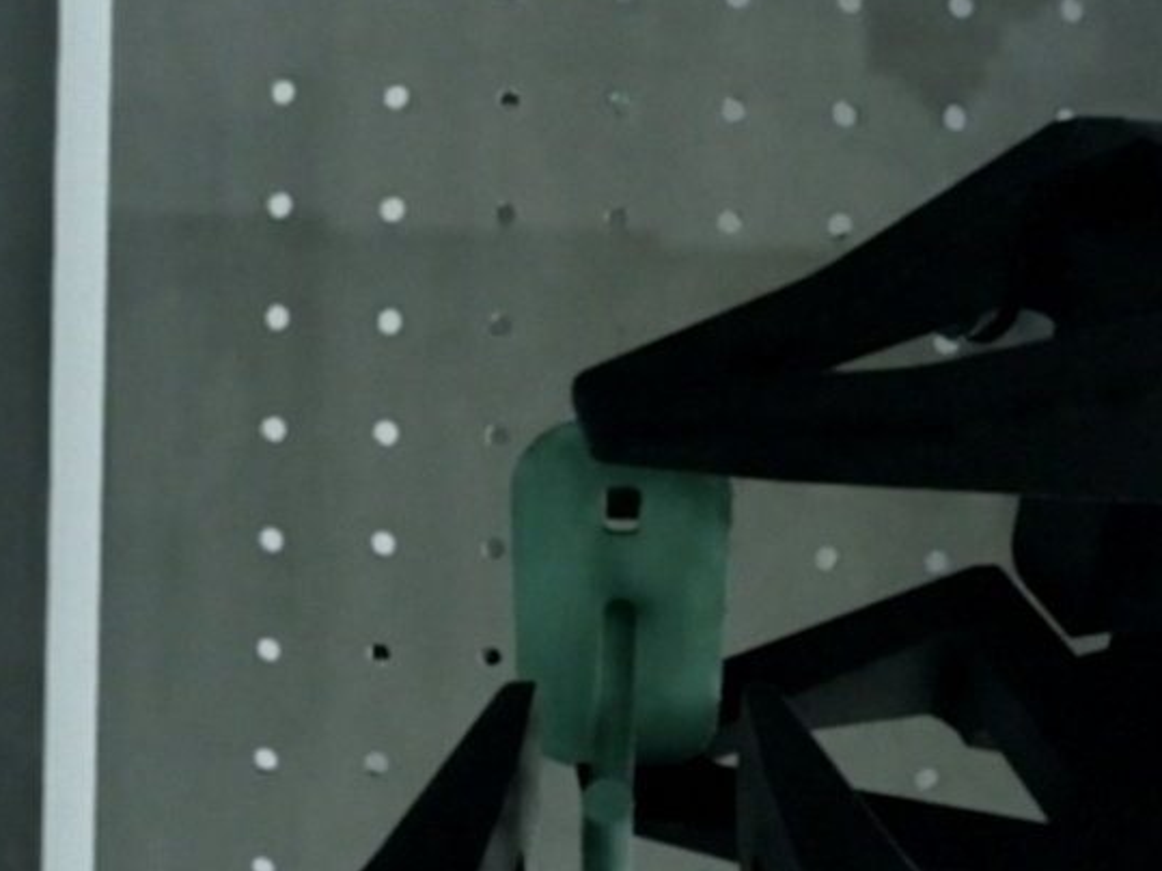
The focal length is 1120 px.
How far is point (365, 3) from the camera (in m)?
0.26
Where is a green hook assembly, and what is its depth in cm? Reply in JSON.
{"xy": [637, 604], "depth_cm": 12.1}
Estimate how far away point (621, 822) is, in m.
0.08
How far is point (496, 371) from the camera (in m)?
0.26
